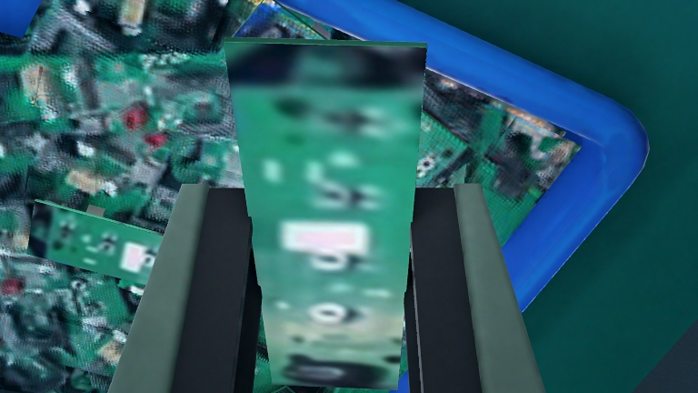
Prompt: The spot at 159,4 vs the green circuit board at 334,119: is the first one nearer the camera?
[a] No [b] Yes
Response: a

Prompt: Depth of the spot at 313,281 from the viewer?
[a] 31.5 cm [b] 13.1 cm [c] 20.4 cm [d] 48.9 cm
Response: b

Prompt: is the camera less than 7 cm away from the spot at 329,386
[a] No [b] Yes
Response: a

Prompt: How far into the scene is the spot at 535,156, counting from the camera?
[a] 26.2 cm [b] 48.6 cm [c] 14.2 cm [d] 7.6 cm
Response: a

Prompt: Camera-to-spot at 1,63 range?
[a] 24.6 cm [b] 13.4 cm
Response: a

Prompt: Out of the spot at 216,166 and the spot at 252,137, which one is the farther away?
[a] the spot at 252,137 [b] the spot at 216,166
Response: b

Prompt: What's the straight distance from the spot at 216,166 over to the green circuit board at 334,119?
[a] 16.6 cm [b] 50.9 cm [c] 29.0 cm
Response: a

